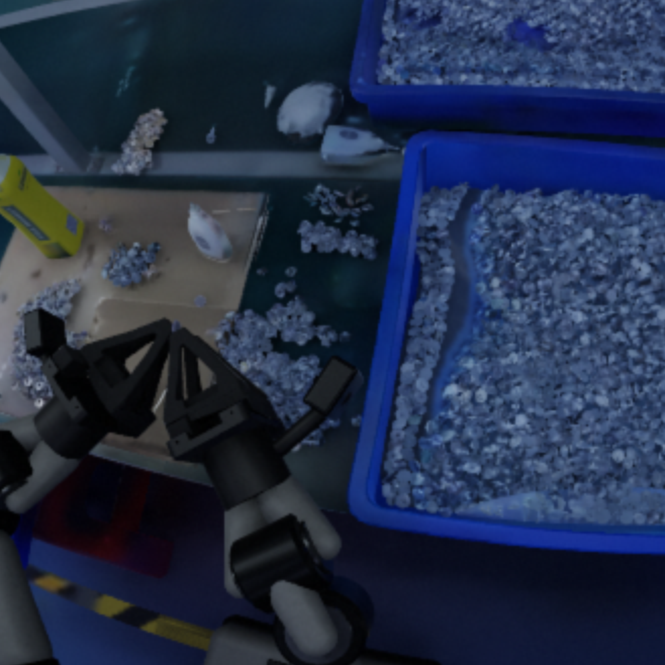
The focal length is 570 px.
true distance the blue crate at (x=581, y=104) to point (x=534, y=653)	112.8 centimeters
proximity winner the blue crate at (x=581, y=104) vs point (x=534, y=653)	the blue crate at (x=581, y=104)
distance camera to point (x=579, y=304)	58.1 centimeters
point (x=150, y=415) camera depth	48.7 centimeters
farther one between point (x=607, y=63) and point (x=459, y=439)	point (x=607, y=63)
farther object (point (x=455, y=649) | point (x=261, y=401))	point (x=455, y=649)
